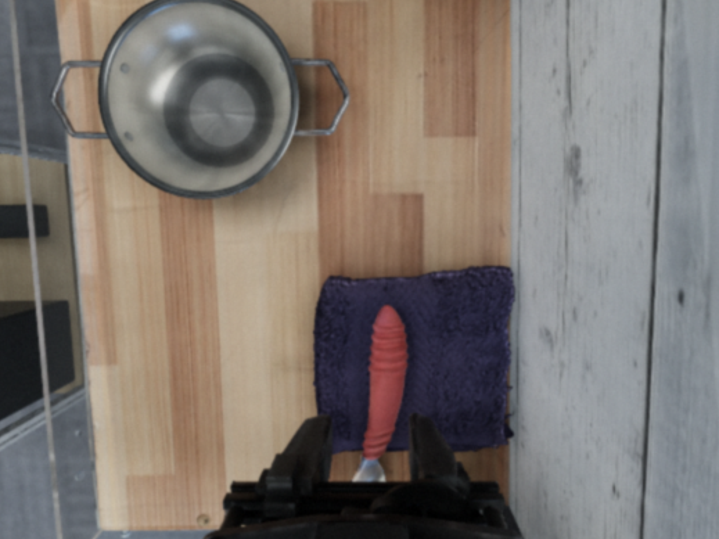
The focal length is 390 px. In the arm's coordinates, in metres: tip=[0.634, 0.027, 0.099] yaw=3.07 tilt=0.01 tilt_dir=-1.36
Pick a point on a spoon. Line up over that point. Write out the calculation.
Spoon: at (391, 372)
Going straight down, the gripper lands at: (369, 411)
Offset right in the image ≈ 0.011 m
Offset up in the image ≈ 0.022 m
Image right, in the arm's axes = (cos(yaw), sin(yaw)) = (cos(3.07), sin(3.07)) = (-0.997, 0.072)
Image up, in the arm's axes = (-sin(yaw), cos(yaw)) = (-0.072, -0.997)
Move = offset right · image right + offset up · image up = 0.011 · (-0.997, 0.072) + 0.022 · (-0.072, -0.997) = (-0.013, -0.021) m
Goal = tip + move = (0.634, 0.027) + (-0.013, -0.021) = (0.621, 0.006) m
Distance to move = √((-0.013)² + (-0.021)²) = 0.025 m
Lined up before the move (within 0.02 m)? 0.025 ≥ 0.02, so no
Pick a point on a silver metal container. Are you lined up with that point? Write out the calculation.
Silver metal container: at (178, 68)
Going straight down, the gripper lands at: (369, 411)
Offset right in the image ≈ -0.104 m
Offset up in the image ≈ 0.182 m
Image right, in the arm's axes = (cos(yaw), sin(yaw)) = (cos(3.07), sin(3.07)) = (-0.997, 0.072)
Image up, in the arm's axes = (-sin(yaw), cos(yaw)) = (-0.072, -0.997)
Move = offset right · image right + offset up · image up = -0.104 · (-0.997, 0.072) + 0.182 · (-0.072, -0.997) = (0.091, -0.189) m
Goal = tip + move = (0.634, 0.027) + (0.091, -0.189) = (0.725, -0.162) m
Distance to move = √(0.091² + (-0.189)²) = 0.210 m
Lined up (within 0.02 m)? 0.210 ≥ 0.02, so no
